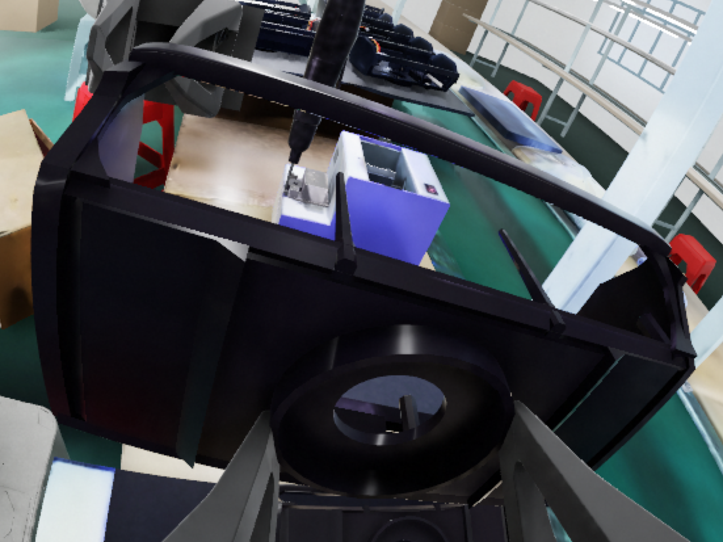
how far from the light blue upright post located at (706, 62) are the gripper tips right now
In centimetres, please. About 38.5 centimetres
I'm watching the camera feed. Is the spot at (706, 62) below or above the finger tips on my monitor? Above
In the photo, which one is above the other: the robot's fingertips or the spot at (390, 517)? The robot's fingertips
